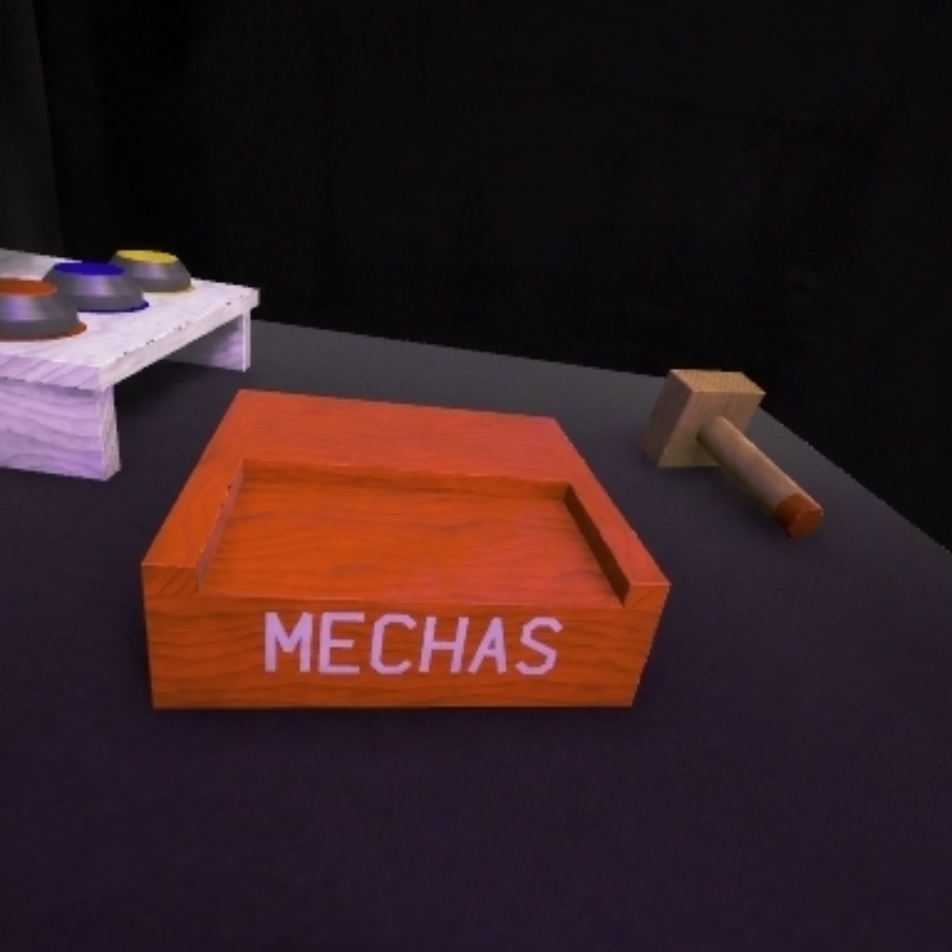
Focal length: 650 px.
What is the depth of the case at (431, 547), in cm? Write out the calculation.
Real size ~ 13.2 cm
Opposite edges: (149, 549), (644, 546)
Apparent size = sqrt((644 - 149)**2 + (549 - 546)**2) = 495 px
Depth = focal length * real size / apparent size = 650 * 13.2 / 495 = 17.3 cm
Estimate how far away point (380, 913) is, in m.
0.131
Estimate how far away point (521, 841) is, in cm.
15.0
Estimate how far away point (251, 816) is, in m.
0.145
